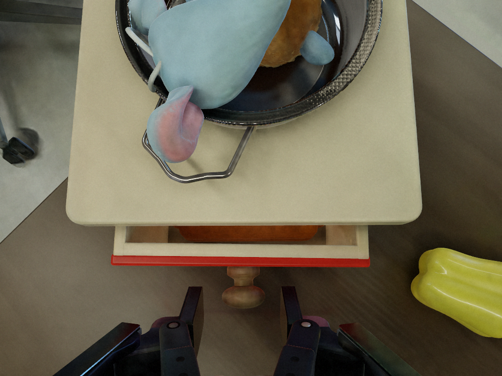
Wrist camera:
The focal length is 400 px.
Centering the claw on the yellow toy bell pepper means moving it 121 millimeters to the right and 8 millimeters up.
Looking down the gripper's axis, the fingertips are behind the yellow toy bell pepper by 19 millimeters.
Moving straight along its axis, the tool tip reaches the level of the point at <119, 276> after 53 millimeters.
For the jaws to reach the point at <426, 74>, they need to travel 135 millimeters to the right, 127 millimeters up and 109 millimeters forward.
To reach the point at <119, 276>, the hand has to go left.
